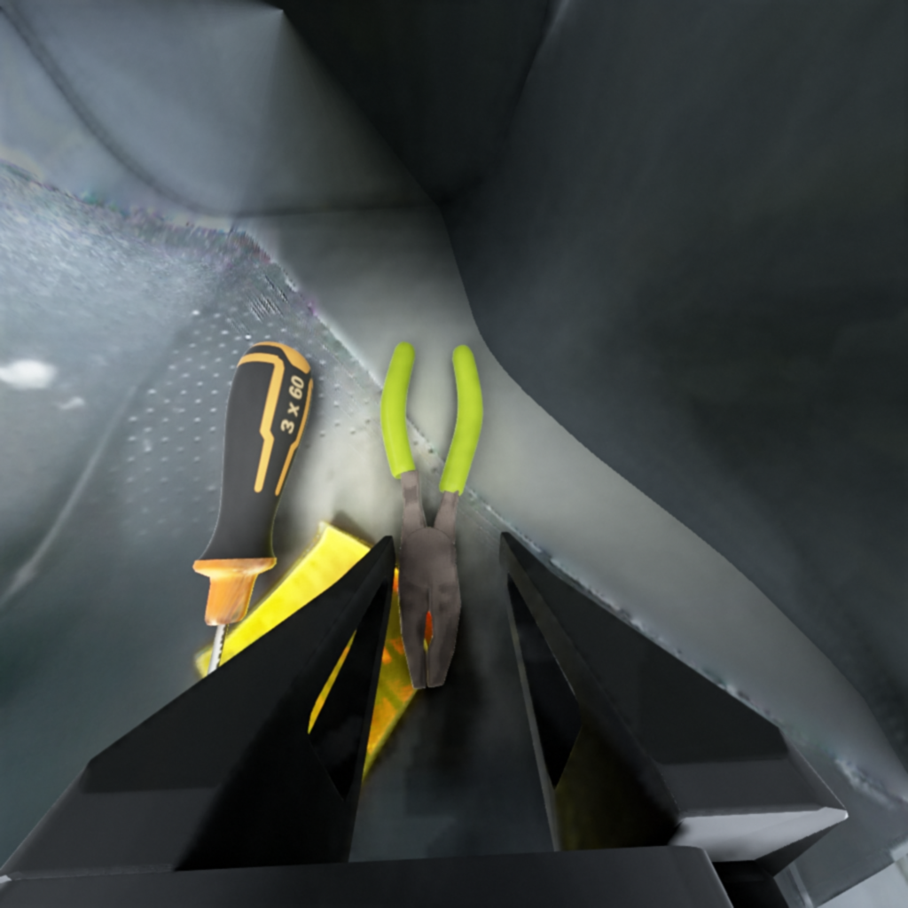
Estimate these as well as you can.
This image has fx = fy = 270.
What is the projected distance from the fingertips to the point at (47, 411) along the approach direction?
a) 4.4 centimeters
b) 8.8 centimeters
a) 4.4 centimeters
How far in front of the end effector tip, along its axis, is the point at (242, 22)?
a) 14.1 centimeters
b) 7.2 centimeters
a) 14.1 centimeters
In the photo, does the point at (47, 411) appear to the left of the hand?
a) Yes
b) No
a) Yes
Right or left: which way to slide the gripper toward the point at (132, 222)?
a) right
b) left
b) left
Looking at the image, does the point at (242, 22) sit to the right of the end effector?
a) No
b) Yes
a) No
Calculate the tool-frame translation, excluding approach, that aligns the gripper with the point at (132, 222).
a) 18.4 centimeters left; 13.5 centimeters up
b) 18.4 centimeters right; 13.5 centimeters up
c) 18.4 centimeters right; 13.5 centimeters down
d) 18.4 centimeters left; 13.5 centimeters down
a) 18.4 centimeters left; 13.5 centimeters up
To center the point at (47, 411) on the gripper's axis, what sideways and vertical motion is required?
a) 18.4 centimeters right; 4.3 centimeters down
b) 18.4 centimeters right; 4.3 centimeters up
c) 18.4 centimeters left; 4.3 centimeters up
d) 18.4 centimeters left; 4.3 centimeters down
c) 18.4 centimeters left; 4.3 centimeters up
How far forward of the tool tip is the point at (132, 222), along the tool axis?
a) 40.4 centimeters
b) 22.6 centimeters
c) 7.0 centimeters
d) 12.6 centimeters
d) 12.6 centimeters
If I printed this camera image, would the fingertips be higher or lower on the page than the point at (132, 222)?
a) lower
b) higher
a) lower
